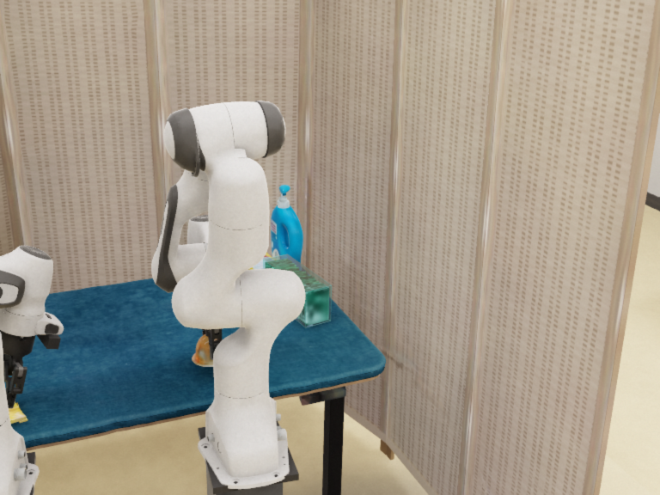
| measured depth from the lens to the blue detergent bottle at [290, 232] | 8.1 ft. |
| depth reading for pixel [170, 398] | 6.3 ft. |
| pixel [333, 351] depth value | 7.0 ft. |
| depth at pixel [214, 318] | 5.2 ft. |
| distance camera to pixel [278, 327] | 5.3 ft. |
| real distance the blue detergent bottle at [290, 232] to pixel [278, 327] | 2.9 ft. |
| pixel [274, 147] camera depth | 5.0 ft. |
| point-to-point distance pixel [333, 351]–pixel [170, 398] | 1.4 ft. |
